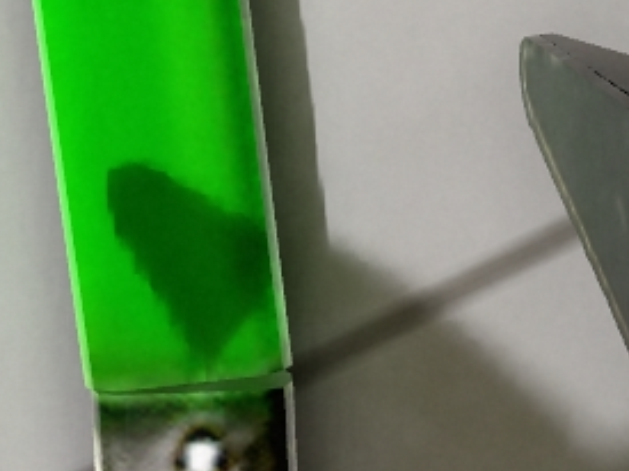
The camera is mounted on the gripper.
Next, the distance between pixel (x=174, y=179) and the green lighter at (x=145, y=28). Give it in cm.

Looks like 1.6 cm.

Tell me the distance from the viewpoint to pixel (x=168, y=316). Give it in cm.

Around 16.7 cm.

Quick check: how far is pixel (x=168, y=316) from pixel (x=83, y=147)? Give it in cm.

roughly 2.0 cm

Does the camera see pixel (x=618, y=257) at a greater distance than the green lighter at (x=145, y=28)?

No.

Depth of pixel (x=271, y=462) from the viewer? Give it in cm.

Close to 16.8 cm.

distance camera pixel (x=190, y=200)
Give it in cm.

Looks like 16.5 cm.

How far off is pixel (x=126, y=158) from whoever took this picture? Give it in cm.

16.4 cm, roughly.

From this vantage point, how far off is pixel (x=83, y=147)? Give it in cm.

Estimated at 16.4 cm.

